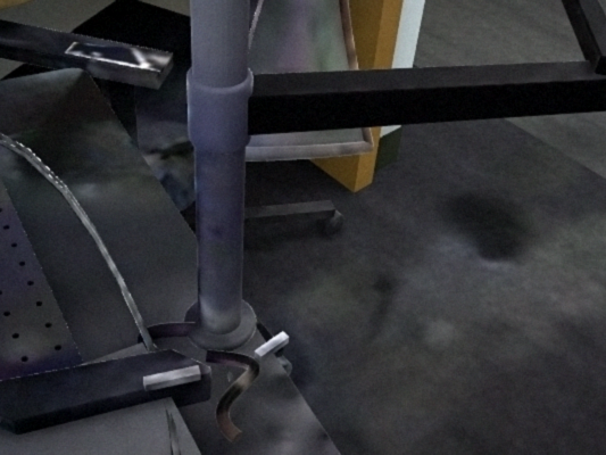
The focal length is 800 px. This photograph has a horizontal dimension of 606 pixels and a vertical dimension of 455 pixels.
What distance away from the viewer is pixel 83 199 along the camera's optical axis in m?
0.771

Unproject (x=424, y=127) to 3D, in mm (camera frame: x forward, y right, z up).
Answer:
(2193, 336, 274)

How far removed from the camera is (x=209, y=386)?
600 mm

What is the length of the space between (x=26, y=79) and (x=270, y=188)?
1.067 m

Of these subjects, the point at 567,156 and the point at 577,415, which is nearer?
the point at 577,415

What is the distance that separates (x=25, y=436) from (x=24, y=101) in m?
0.443

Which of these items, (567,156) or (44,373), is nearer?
(44,373)

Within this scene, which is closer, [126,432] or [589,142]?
[126,432]

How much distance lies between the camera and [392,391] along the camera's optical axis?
153.4 cm

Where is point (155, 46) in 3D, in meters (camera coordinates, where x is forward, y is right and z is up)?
(1.502, -0.276, 0.339)

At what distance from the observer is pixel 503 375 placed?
62.28 inches

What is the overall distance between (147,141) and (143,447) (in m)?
0.797

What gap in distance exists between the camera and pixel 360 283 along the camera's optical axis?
1739 mm

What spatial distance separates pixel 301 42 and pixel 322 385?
649 mm

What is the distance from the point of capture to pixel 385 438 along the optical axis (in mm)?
1457

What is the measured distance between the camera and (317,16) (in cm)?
132.6

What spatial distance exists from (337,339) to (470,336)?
0.280 m

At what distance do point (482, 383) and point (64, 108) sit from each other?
1.019 metres

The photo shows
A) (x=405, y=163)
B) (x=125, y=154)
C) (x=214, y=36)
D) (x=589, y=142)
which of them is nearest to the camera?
(x=214, y=36)

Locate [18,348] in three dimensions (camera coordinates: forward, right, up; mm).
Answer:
(619, -218, -93)

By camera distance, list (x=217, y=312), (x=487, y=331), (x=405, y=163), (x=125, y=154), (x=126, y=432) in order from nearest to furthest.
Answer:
(x=126, y=432)
(x=217, y=312)
(x=125, y=154)
(x=487, y=331)
(x=405, y=163)

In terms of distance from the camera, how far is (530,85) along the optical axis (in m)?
0.579

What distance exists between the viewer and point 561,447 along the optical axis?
4.820ft
